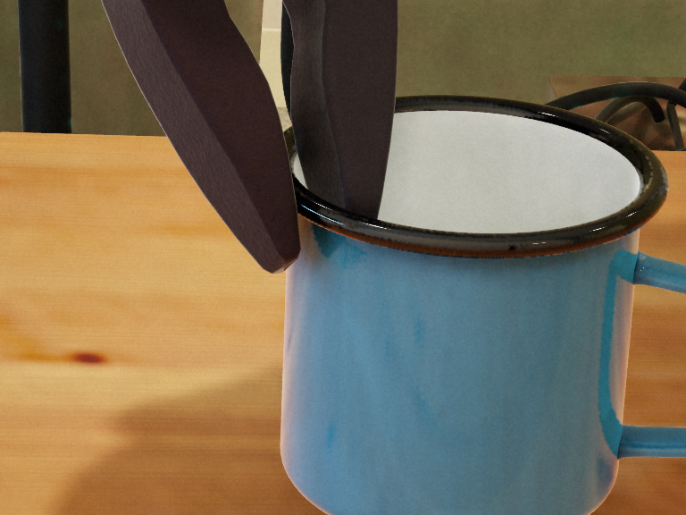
Input: I want to know how far the spot at pixel 233,378 is from the camera. Tell me briefly.
Output: About 0.622 m from the camera.
Input: Tell me the distance between the spot at pixel 671,118 and the spot at pixel 154,424. Tell me briefly.
Output: It's about 0.698 m.
Input: does the spot at pixel 241,148 sit further than 0.2 m away from the lens
Answer yes or no.
Output: yes
